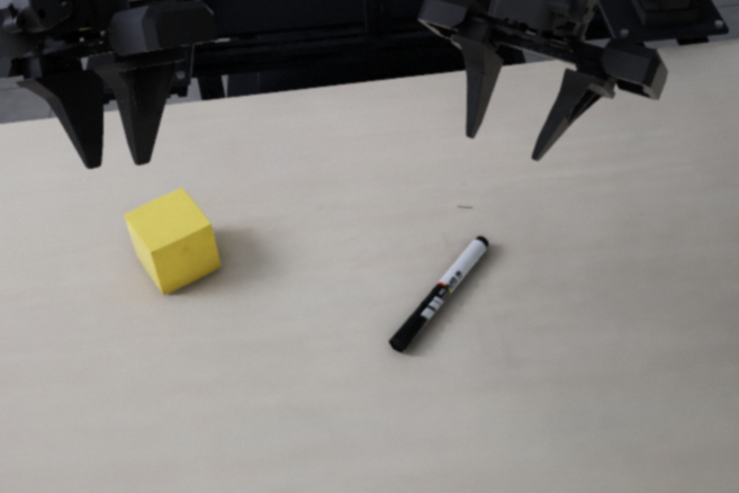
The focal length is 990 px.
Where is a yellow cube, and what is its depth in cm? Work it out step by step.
Pixel: (183, 258)
Edge pixels: (154, 199), (194, 280)
Apparent span = √((194 - 154)² + (280 - 199)²) = 90 px
Actual span ≈ 8.3 cm
Depth = focal length × actual span / apparent span = 990 × 8.3 / 90 = 91.3 cm
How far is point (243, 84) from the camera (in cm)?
195.1
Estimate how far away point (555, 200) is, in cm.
94.9
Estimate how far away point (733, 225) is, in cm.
90.6
